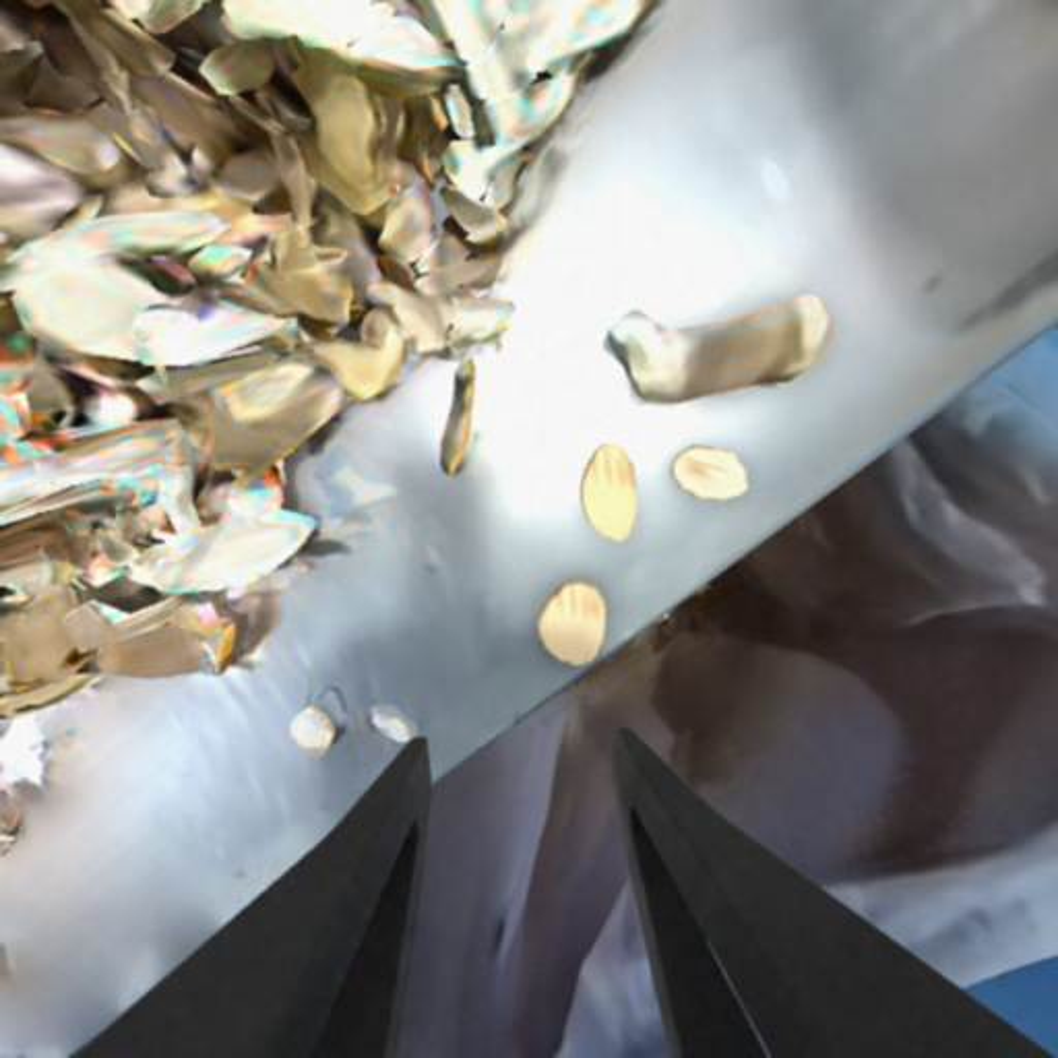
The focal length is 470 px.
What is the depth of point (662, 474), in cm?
16.1
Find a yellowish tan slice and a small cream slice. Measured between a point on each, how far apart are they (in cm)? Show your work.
Yellowish tan slice: at (606, 480), depth ≈ 15.8 cm
Small cream slice: at (697, 480), depth ≈ 15.9 cm
Difference in the image plane ≈ 3.1 cm
Depth difference = 15.9 - 15.8 = 0.1 cm
Total distance = sqrt(difference in the image plane^2 + depth difference^2) = sqrt(3.1^2 + 0.1^2) = 3.1 cm
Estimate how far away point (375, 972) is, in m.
0.075
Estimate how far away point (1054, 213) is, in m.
0.147
